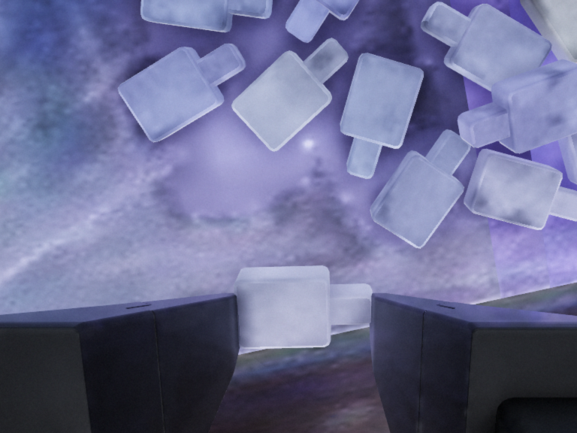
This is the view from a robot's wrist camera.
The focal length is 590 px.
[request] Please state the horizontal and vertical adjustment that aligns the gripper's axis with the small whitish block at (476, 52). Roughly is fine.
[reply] Right 4 centimeters, then up 6 centimeters.
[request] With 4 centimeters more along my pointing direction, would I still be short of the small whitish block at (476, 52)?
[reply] No.
